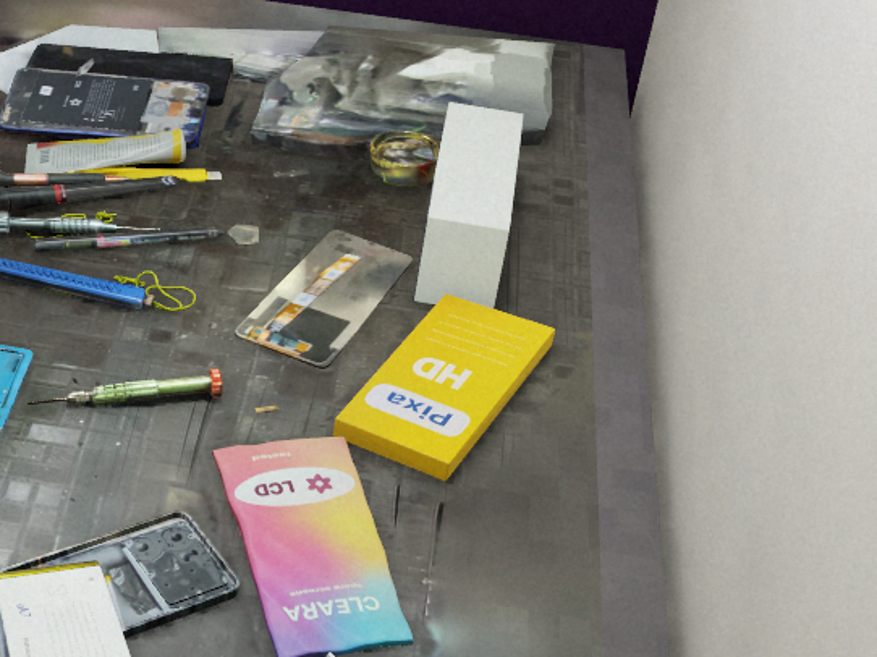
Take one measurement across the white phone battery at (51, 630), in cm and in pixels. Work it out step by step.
True size ≈ 6.5 cm
Opposite edges: (6, 640), (116, 616)
Size in the image = √((116 − 6)² + (640 − 616)²) = 113 px
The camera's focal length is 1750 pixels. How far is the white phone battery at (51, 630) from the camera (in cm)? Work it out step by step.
Distance from the camera = focal length × true size ÷ size in the image = 1750 × 6.5 ÷ 113 = 100.7 cm
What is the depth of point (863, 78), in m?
0.874
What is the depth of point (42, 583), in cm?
103.5
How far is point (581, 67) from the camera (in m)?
1.632
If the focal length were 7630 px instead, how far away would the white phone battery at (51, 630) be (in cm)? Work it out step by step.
Distance from the camera = focal length × true size ÷ size in the image = 7630 × 6.5 ÷ 113 = 438.9 cm
